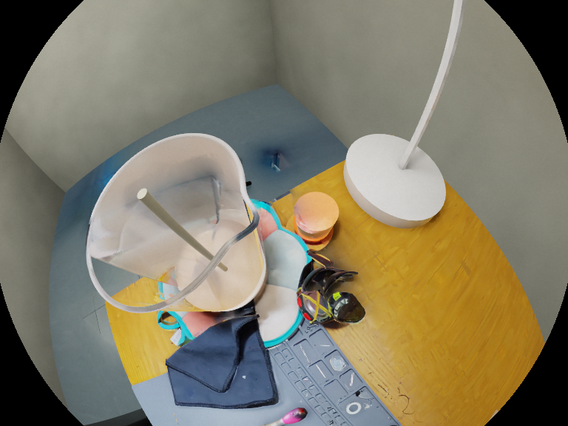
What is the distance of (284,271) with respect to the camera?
217 millimetres

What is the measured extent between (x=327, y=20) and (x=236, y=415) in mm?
1648

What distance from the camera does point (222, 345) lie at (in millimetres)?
167

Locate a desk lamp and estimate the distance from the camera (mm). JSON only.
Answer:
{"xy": [399, 179], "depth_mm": 248}

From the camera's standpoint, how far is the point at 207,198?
186mm

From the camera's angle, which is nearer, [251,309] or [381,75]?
[251,309]

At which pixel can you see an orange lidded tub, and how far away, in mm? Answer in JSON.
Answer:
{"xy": [314, 208], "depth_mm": 212}

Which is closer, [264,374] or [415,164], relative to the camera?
[264,374]

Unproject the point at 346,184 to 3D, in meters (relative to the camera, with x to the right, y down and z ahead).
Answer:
(0.090, -0.041, 0.280)

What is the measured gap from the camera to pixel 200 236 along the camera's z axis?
0.684 ft

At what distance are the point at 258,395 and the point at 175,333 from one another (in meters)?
0.121

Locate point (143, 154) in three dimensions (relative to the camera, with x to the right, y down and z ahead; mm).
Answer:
(-108, -45, 125)

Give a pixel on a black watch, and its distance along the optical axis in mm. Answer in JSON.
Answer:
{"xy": [355, 311], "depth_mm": 176}

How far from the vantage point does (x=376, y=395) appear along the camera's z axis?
0.465 feet

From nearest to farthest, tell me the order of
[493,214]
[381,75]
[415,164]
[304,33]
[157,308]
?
[157,308] → [415,164] → [493,214] → [381,75] → [304,33]

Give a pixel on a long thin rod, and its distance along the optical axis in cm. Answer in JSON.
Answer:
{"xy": [165, 217], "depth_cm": 8.8}

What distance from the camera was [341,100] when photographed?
1224 mm

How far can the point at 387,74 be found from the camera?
74.5cm

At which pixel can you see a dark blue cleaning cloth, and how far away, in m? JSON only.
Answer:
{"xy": [208, 384], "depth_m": 0.158}

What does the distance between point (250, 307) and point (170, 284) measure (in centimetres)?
8.8

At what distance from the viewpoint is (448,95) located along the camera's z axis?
20.09 inches

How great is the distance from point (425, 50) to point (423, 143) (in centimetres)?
44.5
